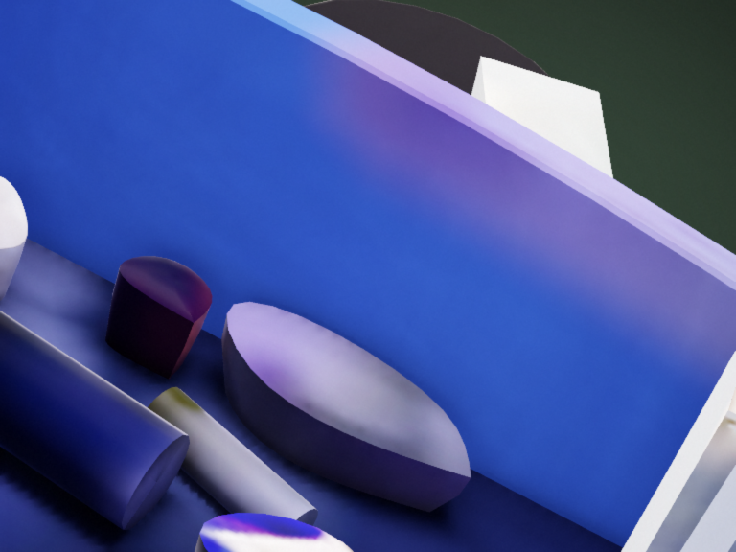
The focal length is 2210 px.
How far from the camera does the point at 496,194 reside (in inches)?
37.73

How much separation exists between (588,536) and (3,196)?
0.308 metres

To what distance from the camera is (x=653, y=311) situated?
962 millimetres

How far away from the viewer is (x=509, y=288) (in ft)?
3.218

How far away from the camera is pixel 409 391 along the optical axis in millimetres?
1001

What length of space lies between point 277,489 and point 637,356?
0.170 meters

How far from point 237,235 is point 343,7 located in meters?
0.935

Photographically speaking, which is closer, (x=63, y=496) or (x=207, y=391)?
(x=63, y=496)

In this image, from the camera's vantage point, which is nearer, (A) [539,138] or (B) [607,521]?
(A) [539,138]

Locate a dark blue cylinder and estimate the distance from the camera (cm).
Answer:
(89, 417), 91.6 cm

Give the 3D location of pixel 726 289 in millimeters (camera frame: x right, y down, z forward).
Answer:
(153, 6, 944)

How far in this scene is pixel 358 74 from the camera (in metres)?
0.951

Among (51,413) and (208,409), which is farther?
(208,409)

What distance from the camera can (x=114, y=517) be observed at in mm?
918

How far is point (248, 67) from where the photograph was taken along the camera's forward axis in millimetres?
968

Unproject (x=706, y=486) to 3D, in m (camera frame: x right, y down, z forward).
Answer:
(0.129, 0.080, 0.839)

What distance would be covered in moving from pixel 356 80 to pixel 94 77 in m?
0.126

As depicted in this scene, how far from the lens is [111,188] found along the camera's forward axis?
40.45 inches
